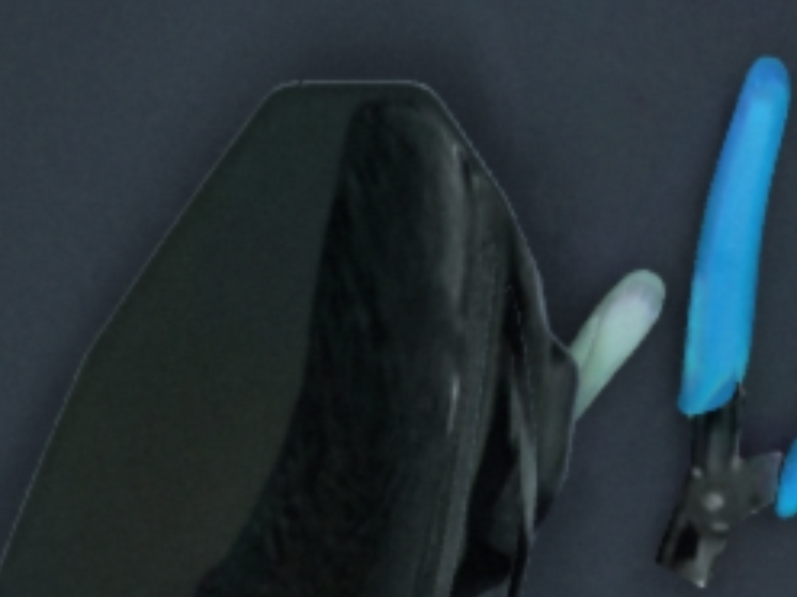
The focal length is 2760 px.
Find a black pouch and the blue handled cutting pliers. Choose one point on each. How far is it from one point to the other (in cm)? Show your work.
Black pouch: pixel (281, 588), depth ~ 58.4 cm
Blue handled cutting pliers: pixel (721, 277), depth ~ 62.3 cm
Difference across the image ~ 12.1 cm
Depth difference = 62.3 - 58.4 = 3.9 cm
Distance = sqrt(difference across the image**2 + depth difference**2) = sqrt(12.1**2 + 3.9**2) = 12.7 cm
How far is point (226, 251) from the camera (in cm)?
61.6
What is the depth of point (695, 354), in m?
0.621
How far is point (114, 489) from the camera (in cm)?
61.1
